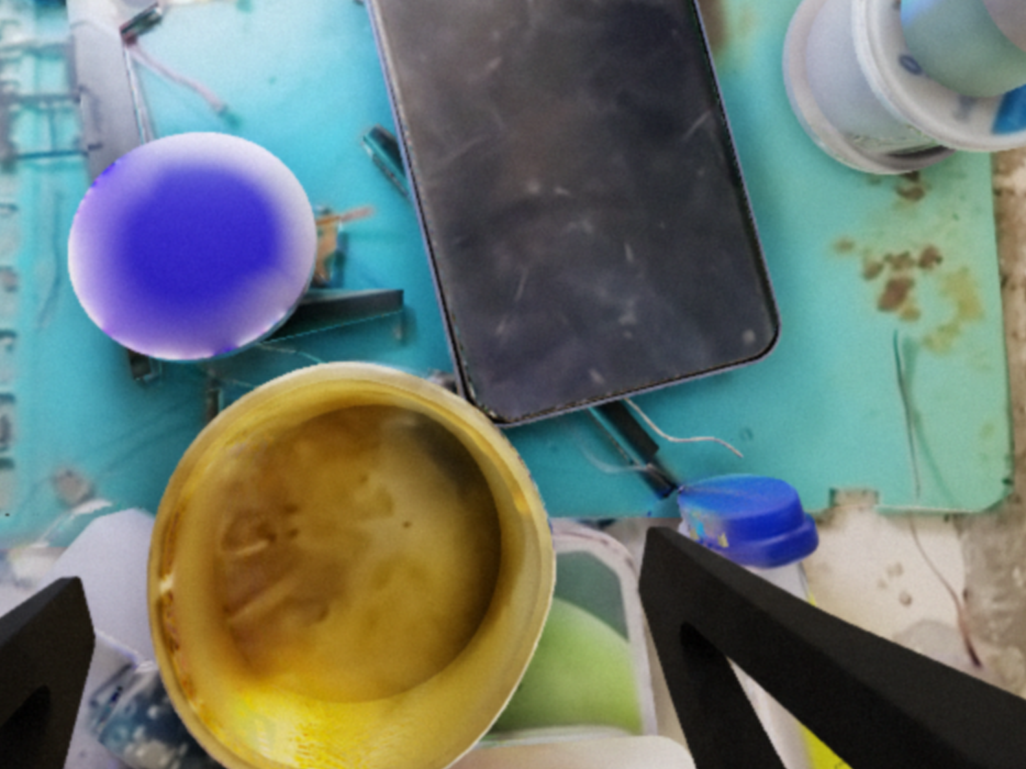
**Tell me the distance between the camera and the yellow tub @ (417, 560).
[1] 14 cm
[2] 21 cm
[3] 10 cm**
[1]

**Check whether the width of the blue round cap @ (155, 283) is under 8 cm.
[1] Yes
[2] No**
[1]

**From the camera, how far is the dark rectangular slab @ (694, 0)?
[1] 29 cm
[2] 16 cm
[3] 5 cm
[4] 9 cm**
[2]

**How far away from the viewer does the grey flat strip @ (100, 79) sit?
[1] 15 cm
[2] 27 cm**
[1]

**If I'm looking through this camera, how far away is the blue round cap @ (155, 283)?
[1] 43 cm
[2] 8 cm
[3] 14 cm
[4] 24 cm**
[3]

